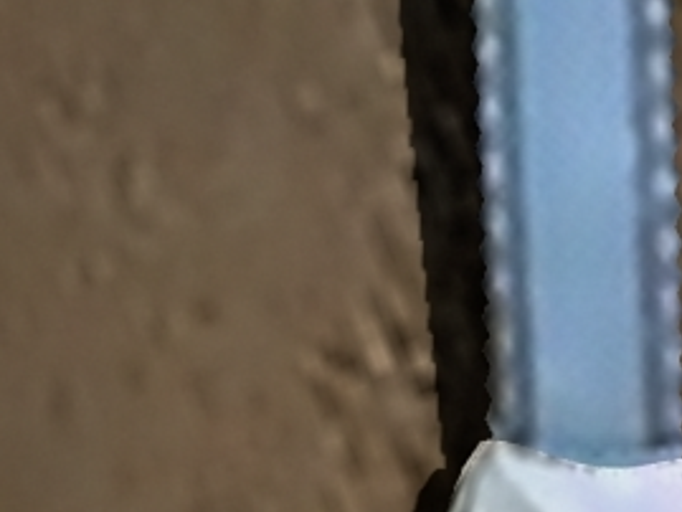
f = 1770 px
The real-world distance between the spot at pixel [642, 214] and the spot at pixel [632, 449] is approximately 1 inch.
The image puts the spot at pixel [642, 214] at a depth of 8 inches.
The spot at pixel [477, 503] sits 8 inches from the camera.
